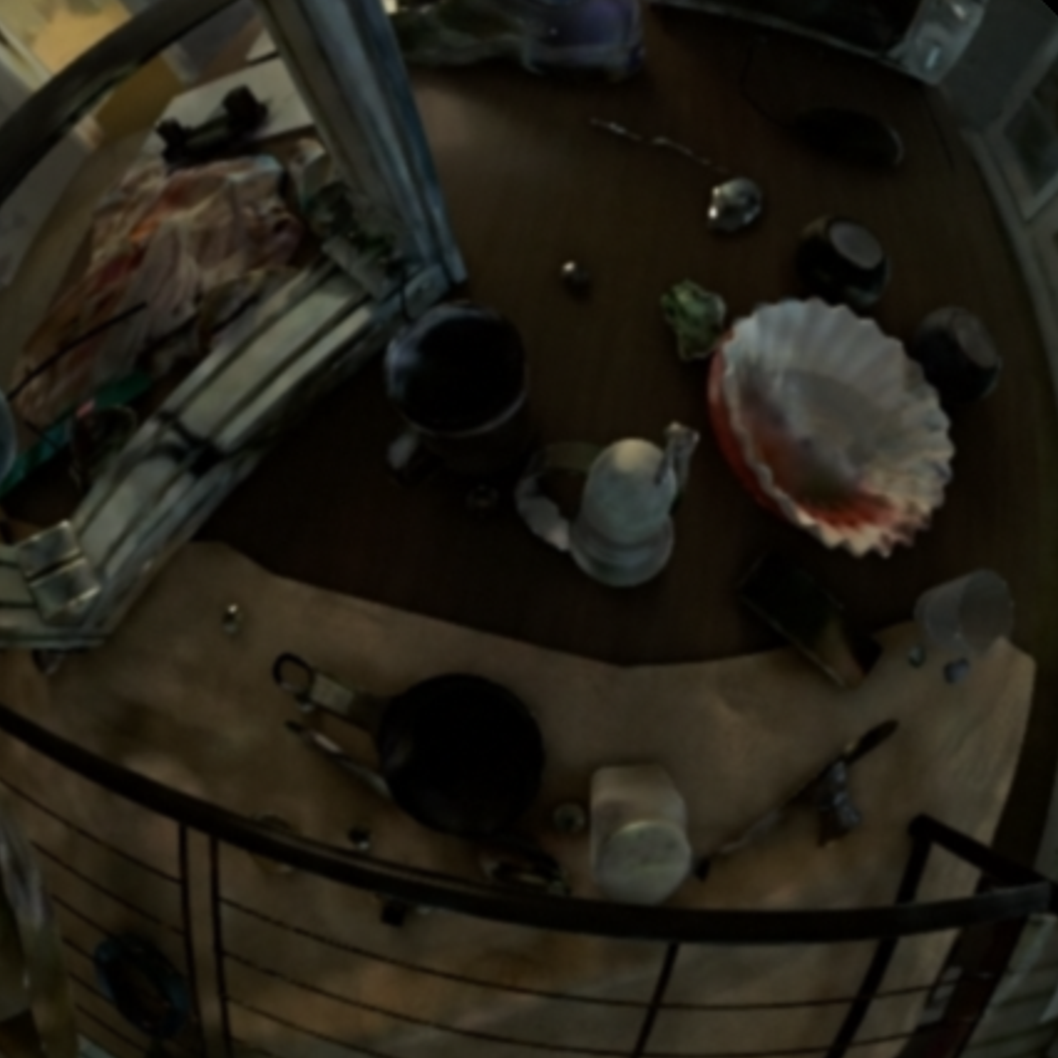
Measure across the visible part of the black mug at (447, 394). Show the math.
Physical size ≈ 7.1 cm
Edge pixels: (387, 396), (531, 392)
Apparent size = √((531 - 387)² + (396 - 392)²) = 144 px
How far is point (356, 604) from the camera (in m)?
0.331
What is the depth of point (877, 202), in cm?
31.1
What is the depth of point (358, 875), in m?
0.173
